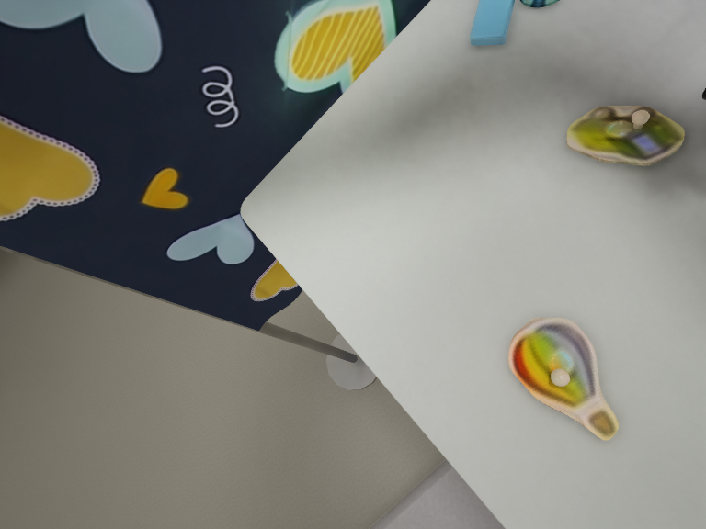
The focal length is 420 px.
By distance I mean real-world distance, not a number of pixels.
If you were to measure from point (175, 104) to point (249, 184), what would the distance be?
0.116 metres

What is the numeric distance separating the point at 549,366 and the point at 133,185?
35.7 centimetres

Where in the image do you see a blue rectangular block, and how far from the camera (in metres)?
(491, 11), 0.353 metres

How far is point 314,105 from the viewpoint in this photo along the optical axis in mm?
422

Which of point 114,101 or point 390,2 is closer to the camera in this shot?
point 114,101

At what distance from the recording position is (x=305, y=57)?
1.246ft

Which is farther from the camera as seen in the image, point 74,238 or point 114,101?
point 74,238

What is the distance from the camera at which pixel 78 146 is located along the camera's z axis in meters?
0.322

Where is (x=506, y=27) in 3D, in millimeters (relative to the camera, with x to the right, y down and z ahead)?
(125, -194, 342)

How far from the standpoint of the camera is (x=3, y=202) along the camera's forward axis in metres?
0.319

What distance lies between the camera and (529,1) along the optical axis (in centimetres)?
34.8

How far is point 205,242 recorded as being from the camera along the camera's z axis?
46.2 centimetres

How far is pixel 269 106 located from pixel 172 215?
0.466 feet

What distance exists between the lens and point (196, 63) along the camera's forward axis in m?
0.330

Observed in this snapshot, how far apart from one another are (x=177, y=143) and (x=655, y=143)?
36.2cm

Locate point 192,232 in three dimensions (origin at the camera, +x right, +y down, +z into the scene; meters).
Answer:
(-0.169, -0.033, 0.442)

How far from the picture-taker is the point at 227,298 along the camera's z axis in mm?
551

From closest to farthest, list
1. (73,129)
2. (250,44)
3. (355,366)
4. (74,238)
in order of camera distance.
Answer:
1. (73,129)
2. (250,44)
3. (74,238)
4. (355,366)
